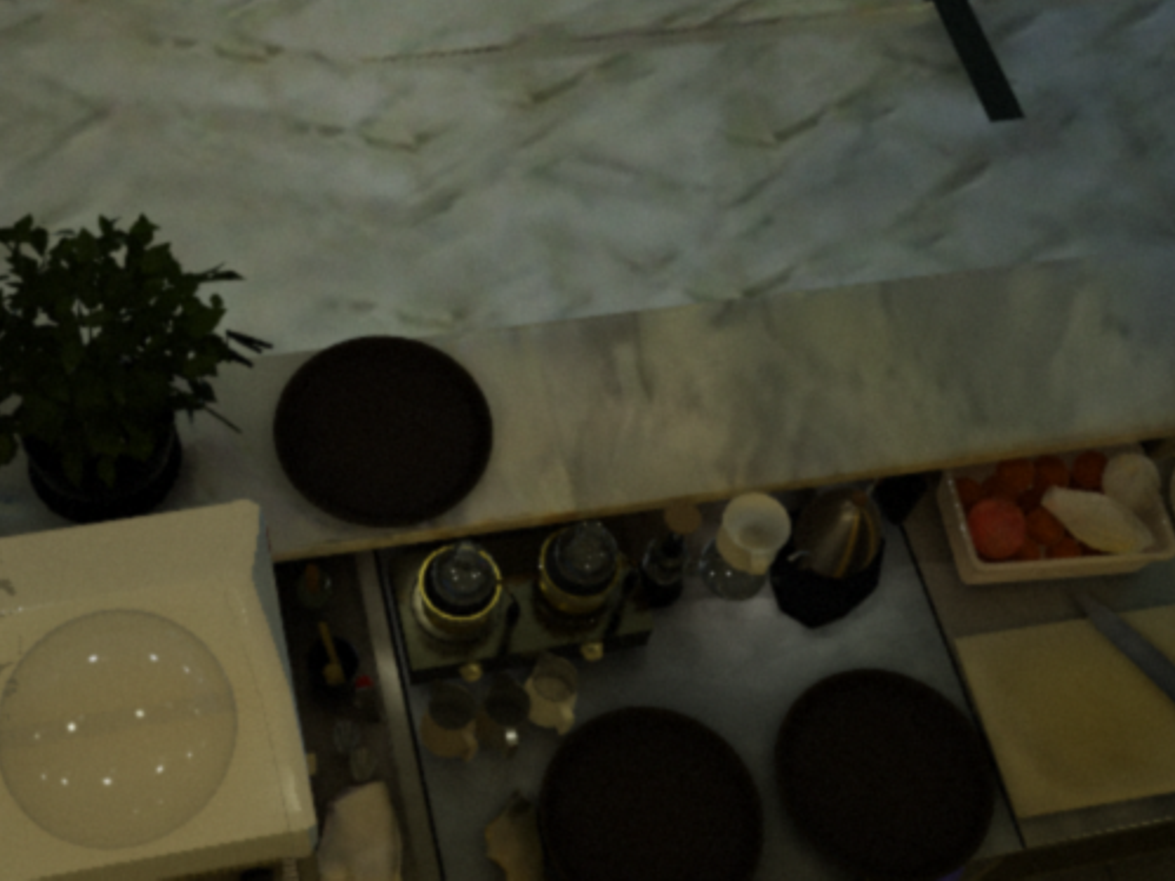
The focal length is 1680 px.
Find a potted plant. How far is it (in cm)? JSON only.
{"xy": [67, 425], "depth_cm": 231.4}
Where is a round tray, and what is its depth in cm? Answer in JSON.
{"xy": [853, 754], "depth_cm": 267.5}
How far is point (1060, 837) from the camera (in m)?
2.631
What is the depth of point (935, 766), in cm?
267.4
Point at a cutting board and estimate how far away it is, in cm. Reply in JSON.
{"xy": [1037, 681], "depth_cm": 275.6}
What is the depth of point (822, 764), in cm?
266.4
